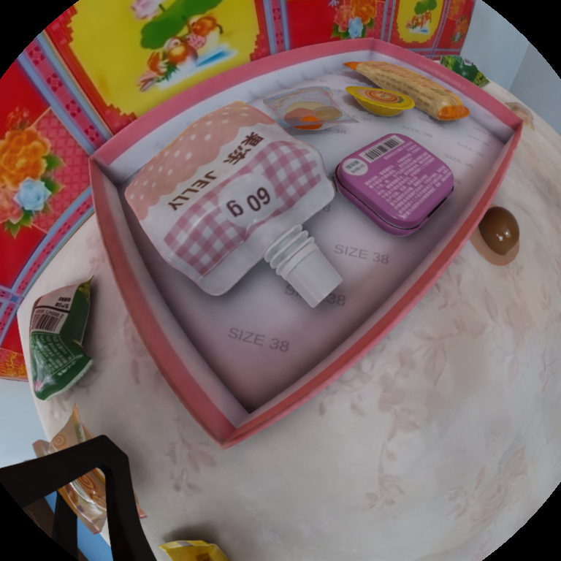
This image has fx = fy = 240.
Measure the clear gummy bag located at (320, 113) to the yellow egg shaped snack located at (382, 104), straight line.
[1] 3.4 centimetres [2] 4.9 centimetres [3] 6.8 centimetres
[2]
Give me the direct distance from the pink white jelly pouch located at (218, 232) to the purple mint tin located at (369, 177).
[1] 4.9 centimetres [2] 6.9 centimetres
[2]
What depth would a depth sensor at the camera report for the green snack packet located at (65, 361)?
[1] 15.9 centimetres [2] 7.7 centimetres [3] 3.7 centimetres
[2]
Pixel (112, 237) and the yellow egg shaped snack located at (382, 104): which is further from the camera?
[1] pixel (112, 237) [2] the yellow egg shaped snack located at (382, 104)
[2]
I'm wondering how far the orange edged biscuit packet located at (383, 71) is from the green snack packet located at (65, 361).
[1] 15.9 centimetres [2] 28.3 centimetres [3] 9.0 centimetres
[2]
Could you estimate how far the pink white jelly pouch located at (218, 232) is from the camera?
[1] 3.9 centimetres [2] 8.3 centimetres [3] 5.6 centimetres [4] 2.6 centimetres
[2]
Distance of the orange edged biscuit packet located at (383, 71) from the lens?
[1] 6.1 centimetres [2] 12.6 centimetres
[2]
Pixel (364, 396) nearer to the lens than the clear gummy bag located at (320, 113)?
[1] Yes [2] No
[1]
